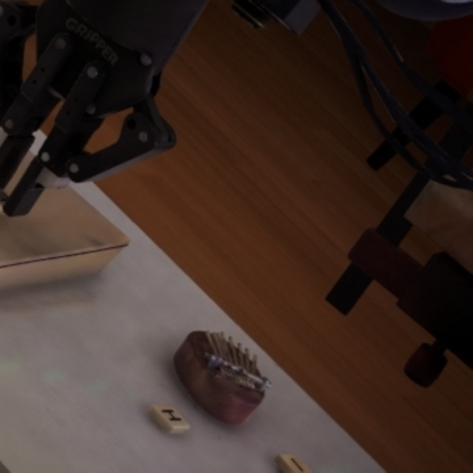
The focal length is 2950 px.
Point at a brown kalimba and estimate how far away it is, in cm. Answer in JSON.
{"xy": [226, 389], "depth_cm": 169.4}
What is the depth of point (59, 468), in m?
1.54
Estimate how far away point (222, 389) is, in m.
1.69
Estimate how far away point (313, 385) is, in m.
3.58
